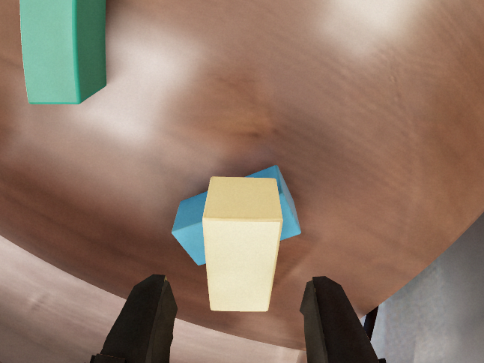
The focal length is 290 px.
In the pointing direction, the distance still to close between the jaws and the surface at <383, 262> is 66 millimeters.
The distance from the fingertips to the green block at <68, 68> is 110 millimeters.
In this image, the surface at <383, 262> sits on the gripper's right.
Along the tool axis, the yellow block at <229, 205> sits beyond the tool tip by 19 millimeters.
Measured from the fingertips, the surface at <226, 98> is 85 millimeters away.
